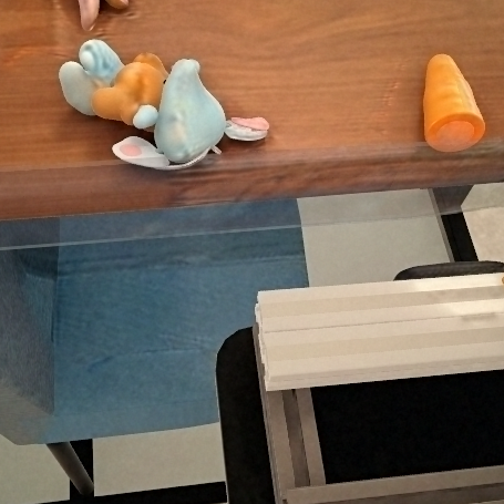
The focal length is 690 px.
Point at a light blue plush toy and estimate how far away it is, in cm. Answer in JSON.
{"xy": [177, 104], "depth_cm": 33.4}
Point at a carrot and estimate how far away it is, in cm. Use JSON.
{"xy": [440, 109], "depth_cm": 35.2}
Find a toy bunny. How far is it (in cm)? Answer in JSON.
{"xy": [86, 16], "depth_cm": 39.4}
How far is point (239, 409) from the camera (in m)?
0.308
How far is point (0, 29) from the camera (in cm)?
39.3
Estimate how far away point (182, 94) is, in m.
0.333
